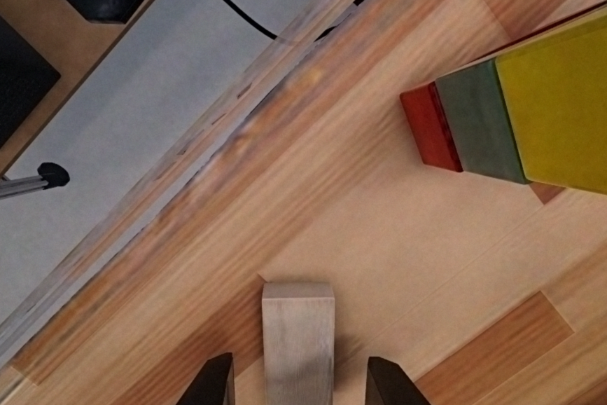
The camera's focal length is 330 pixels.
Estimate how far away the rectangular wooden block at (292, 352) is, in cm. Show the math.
Physical size ≈ 2.9 cm
Opposite edges: (263, 352), (333, 352)
Size in pixels = 333 - 263 = 70 px
Distance from the camera = focal length * physical size / size in pixels = 330 * 2.9 / 70 = 13.7 cm
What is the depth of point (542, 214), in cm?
13.8
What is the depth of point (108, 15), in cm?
13.7
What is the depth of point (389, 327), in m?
0.151
